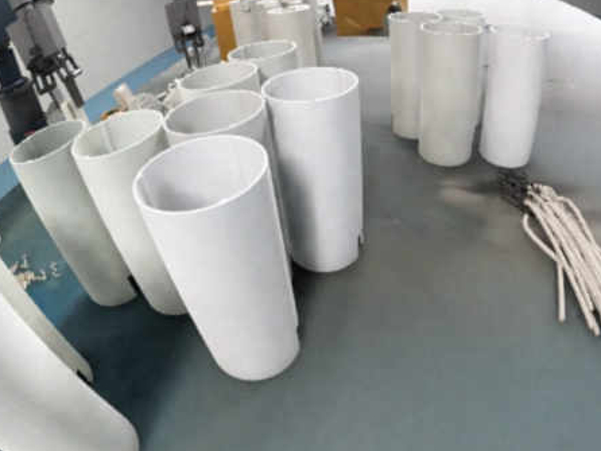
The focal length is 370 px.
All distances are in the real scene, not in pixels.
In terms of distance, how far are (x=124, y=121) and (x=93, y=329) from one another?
0.227 meters

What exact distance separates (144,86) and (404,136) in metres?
0.789

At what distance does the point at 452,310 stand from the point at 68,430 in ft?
1.087

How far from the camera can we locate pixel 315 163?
1.011 feet

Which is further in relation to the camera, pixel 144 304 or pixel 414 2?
pixel 414 2

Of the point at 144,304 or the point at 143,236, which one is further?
the point at 144,304

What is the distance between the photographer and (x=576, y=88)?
0.678 m

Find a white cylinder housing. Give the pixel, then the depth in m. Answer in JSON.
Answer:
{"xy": [59, 416], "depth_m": 0.176}

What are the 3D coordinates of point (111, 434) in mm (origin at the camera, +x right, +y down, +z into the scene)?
(-133, 161, 225)

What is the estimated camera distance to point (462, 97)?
44.2 centimetres

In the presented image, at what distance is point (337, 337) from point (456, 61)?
35.2 centimetres

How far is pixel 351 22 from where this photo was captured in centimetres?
109.3

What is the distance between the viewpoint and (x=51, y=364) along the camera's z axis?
185 mm

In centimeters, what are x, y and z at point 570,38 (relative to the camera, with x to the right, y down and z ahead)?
(101.0, -62.3, 99.7)

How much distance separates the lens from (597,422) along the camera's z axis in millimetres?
220

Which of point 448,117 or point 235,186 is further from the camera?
point 448,117

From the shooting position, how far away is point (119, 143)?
12.55 inches

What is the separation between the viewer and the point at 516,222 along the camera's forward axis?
16.18 inches
